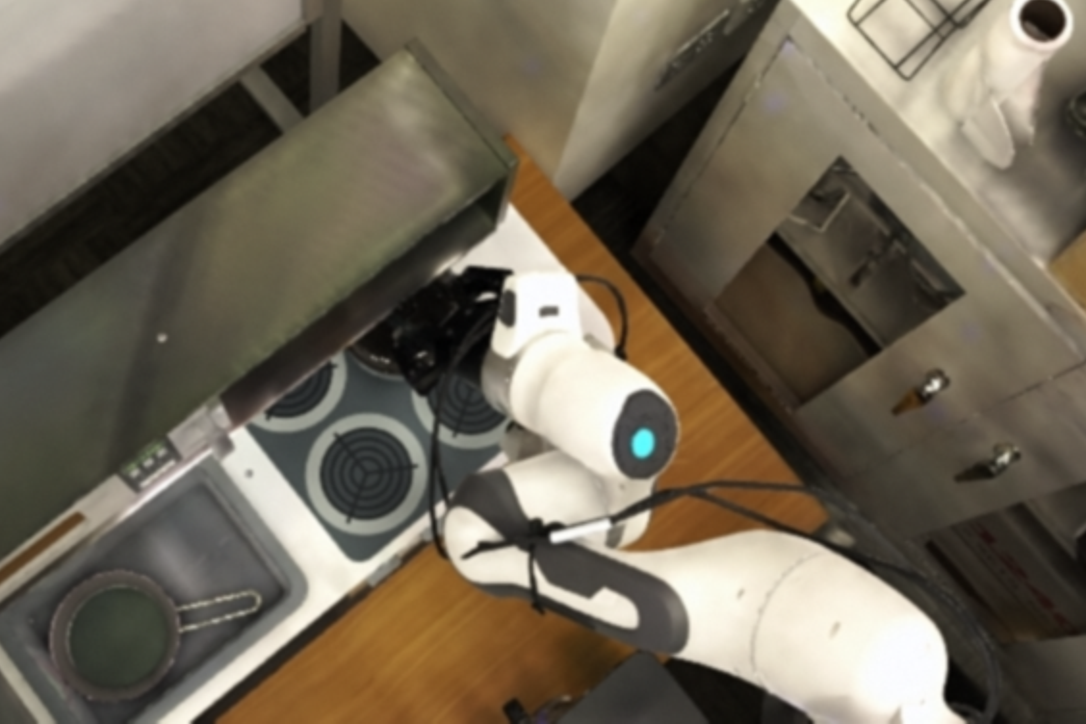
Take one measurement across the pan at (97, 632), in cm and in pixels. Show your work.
Real size ≈ 10.4 cm
Opposite edges: (111, 570), (175, 656)
Size in pixels = √((175 - 111)² + (656 - 570)²) = 107 px
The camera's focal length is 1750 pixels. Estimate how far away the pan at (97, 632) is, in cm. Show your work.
Distance = focal length · real size / size in pixels = 1750 · 10.4 / 107 = 170.1 cm
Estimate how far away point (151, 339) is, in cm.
136.9
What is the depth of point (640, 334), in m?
2.334
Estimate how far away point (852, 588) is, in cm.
122.0
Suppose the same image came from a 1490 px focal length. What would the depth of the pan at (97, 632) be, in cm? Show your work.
Distance = focal length · real size / size in pixels = 1490 · 10.4 / 107 = 144.8 cm
